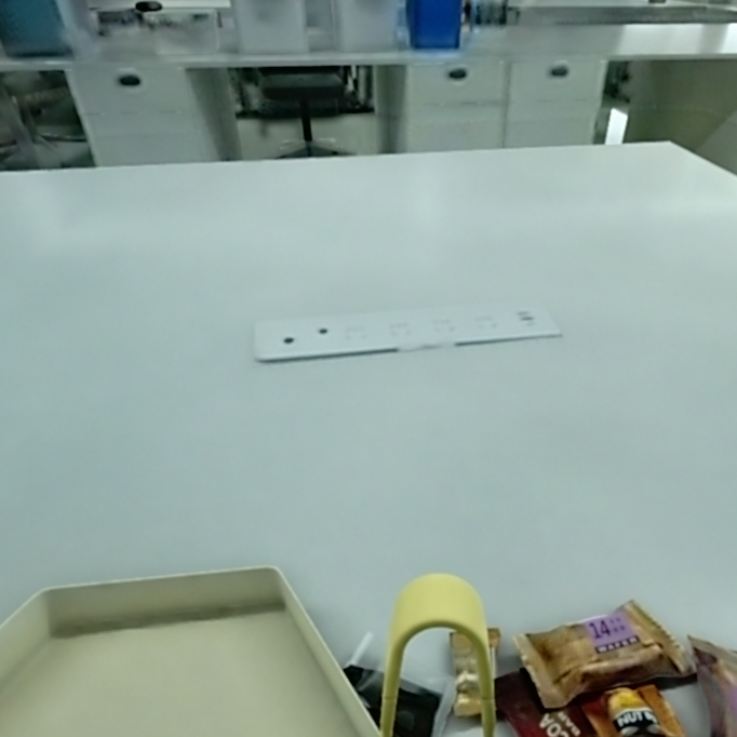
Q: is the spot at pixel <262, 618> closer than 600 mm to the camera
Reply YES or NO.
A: YES
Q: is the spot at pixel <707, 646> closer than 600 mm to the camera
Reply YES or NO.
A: YES
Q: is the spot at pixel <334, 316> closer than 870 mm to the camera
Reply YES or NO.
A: YES
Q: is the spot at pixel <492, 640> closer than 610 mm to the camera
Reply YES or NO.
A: YES
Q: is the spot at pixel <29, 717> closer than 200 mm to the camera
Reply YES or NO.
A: NO
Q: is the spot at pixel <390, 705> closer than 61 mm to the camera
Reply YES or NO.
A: NO
